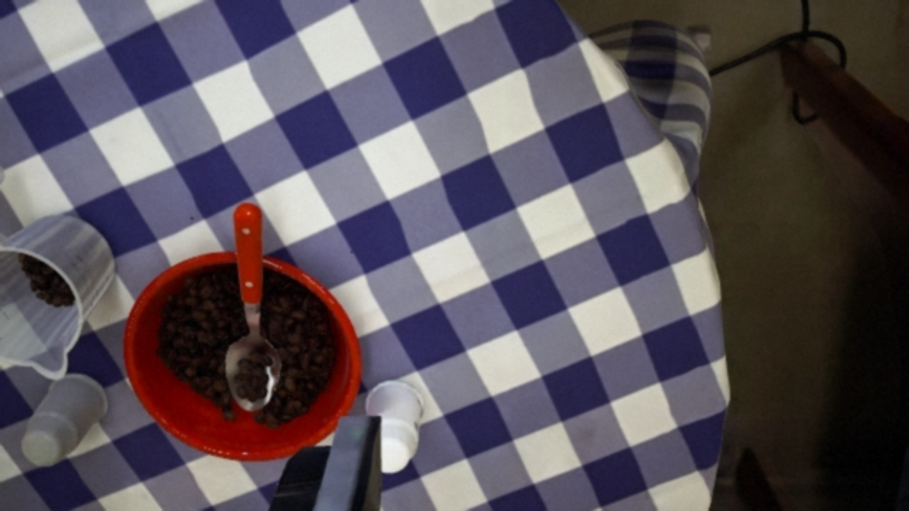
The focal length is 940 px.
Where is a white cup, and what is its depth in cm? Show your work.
Location: (40, 442)
Edge pixels: (26, 458), (94, 379)
Size in pixels = sqrt((94 - 26)**2 + (458 - 379)**2) = 104 px
Physical size ~ 7.7 cm
Distance = focal length * physical size / size in pixels = 940 * 7.7 / 104 = 69.6 cm
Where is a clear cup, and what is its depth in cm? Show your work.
Location: (23, 331)
Edge pixels: (57, 214), (57, 380)
Size in pixels = 380 - 214 = 166 px
Physical size ~ 11.6 cm
Distance = focal length * physical size / size in pixels = 940 * 11.6 / 166 = 65.7 cm
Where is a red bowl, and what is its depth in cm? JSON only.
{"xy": [161, 388], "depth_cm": 67.3}
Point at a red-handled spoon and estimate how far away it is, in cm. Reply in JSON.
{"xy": [253, 274], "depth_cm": 61.4}
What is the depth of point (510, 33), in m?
0.61
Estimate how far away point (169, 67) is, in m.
0.63
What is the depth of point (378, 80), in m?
0.63
